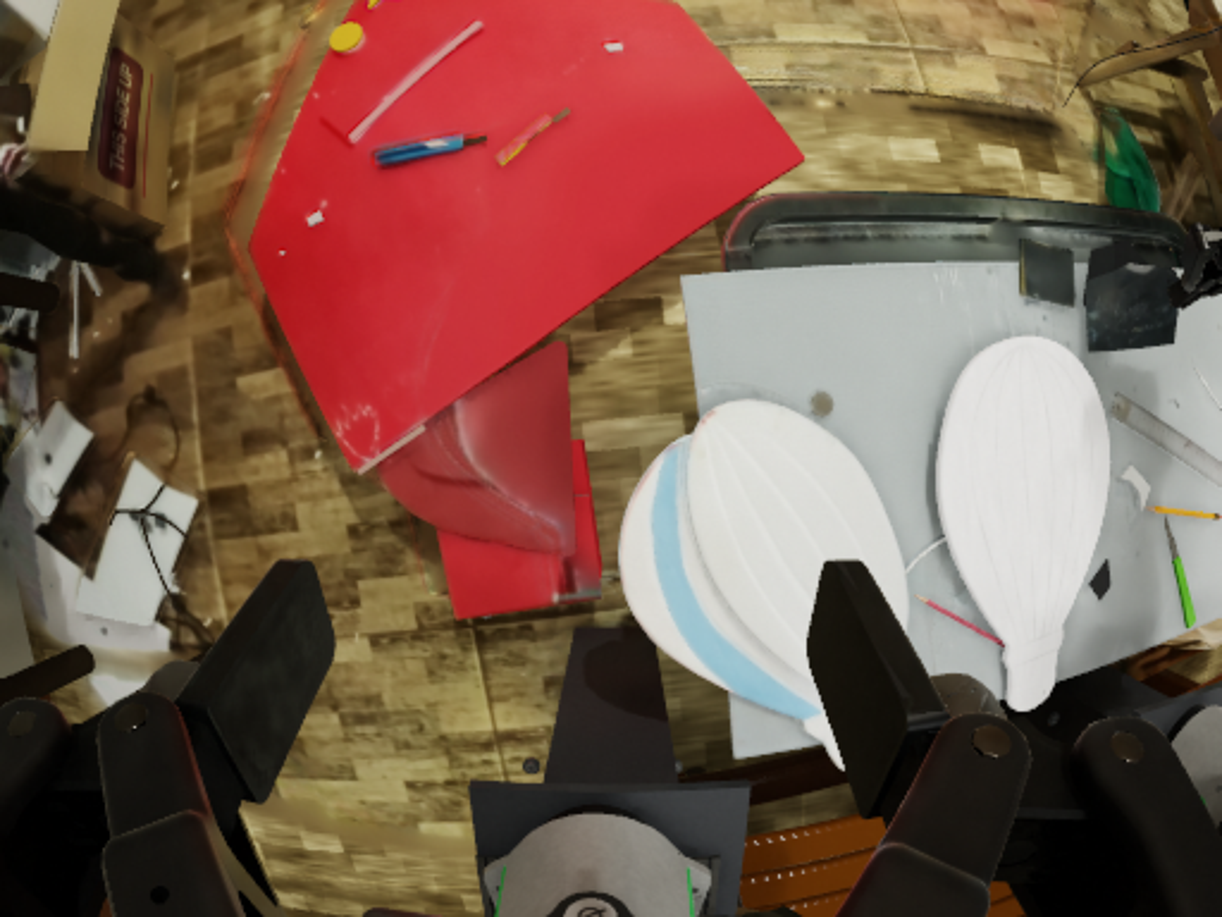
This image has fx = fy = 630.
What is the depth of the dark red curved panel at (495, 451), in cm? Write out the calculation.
True size ≈ 29.0 cm
Edge pixels: (386, 457), (572, 448)
Apparent size = √((572 − 386)² + (457 − 448)²) = 186 px
Depth = focal length × true size ÷ apparent size = 630 × 29.0 ÷ 186 = 98.2 cm
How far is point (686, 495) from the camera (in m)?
0.550
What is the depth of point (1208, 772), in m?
0.372
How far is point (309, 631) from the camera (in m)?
0.096
